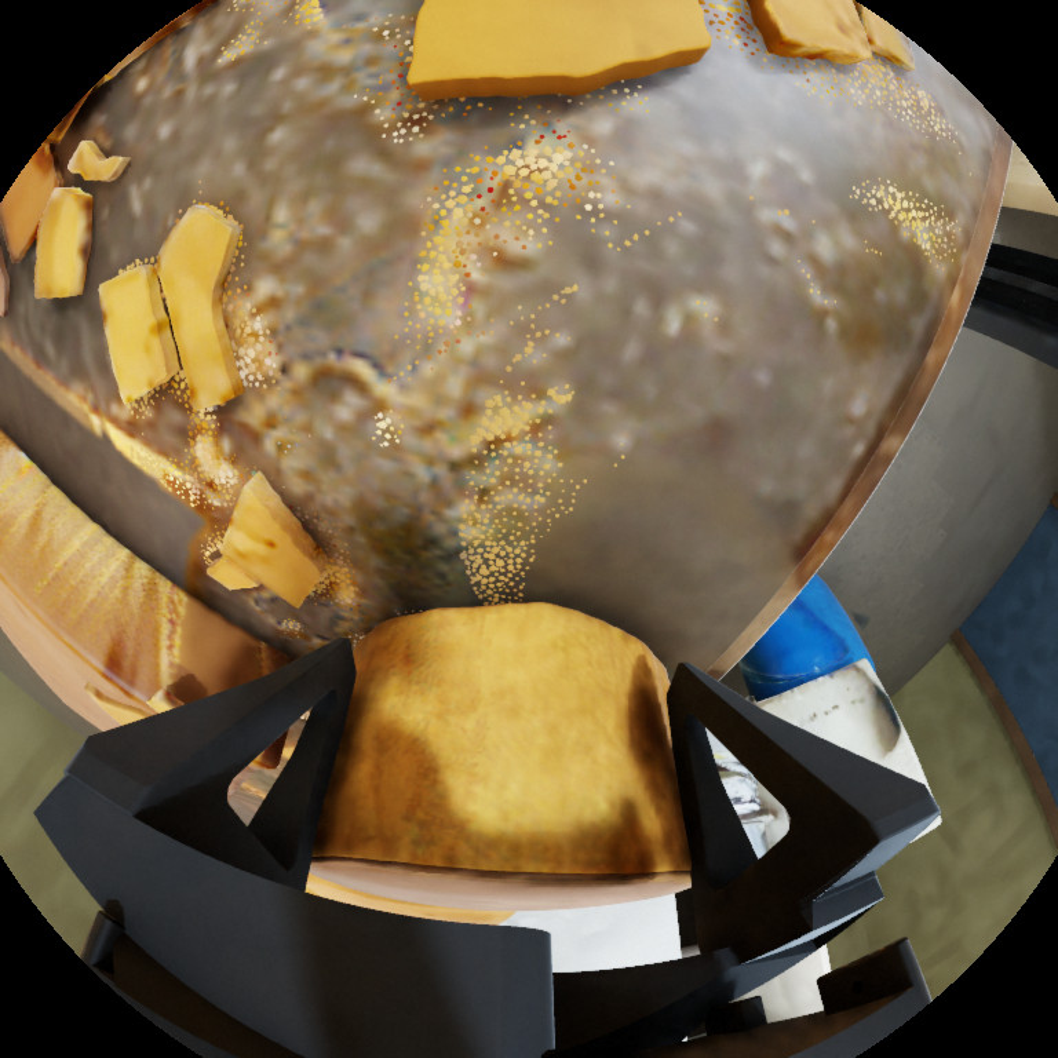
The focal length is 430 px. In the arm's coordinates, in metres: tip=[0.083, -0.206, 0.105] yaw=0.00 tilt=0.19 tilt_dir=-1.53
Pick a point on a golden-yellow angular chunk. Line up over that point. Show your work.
Golden-yellow angular chunk: pixel (262, 550)
Going straight down, the gripper lands at: (516, 613)
Gap right in the picture ≈ -0.077 m
Gap up in the picture ≈ 0.021 m
Picture right, in the arm's axes = (cos(yaw), sin(yaw)) = (cos(0.00), sin(0.00)) = (1.000, 0.000)
Picture up, in the arm's axes = (-sin(yaw), cos(yaw)) = (0.000, 1.000)
Move = gap right * picture right + gap up * picture up = -0.077 * (1.000, 0.000) + 0.021 * (0.000, 1.000) = (-0.077, 0.021) m
Target = tip + move = (0.083, -0.206) + (-0.077, 0.021) = (0.006, -0.185) m
Length of the move = sqrt((-0.077)^2 + 0.021^2) = 0.080 m
Lined up already (within 0.02 m)? 0.080 >= 0.02, so no
